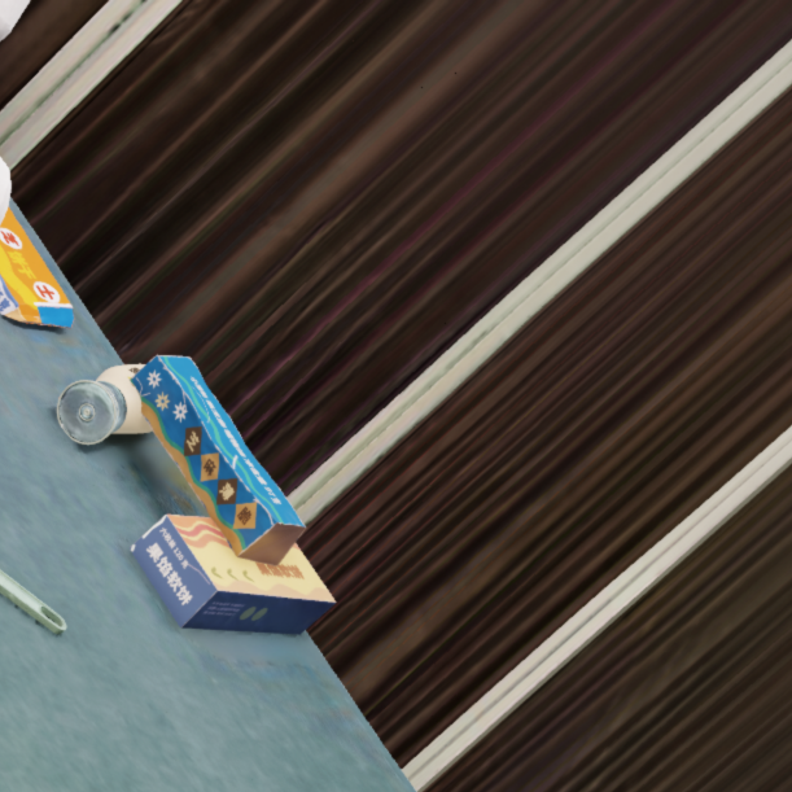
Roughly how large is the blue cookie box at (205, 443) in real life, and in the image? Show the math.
Physical size ≈ 21.7 cm
Edges: (150, 360), (282, 558)
Size in the image = √((282 − 150)² + (558 − 360)²) = 238 px
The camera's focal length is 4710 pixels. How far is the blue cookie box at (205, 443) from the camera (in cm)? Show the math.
Distance from the camera = focal length × physical size / size in the image = 4710 × 21.7 / 238 = 429.4 cm
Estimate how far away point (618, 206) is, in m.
4.74
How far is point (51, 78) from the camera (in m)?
4.70
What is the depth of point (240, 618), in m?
4.19
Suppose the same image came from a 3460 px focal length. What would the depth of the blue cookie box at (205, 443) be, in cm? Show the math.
Distance from the camera = focal length × physical size / size in the image = 3460 × 21.7 / 238 = 315.5 cm
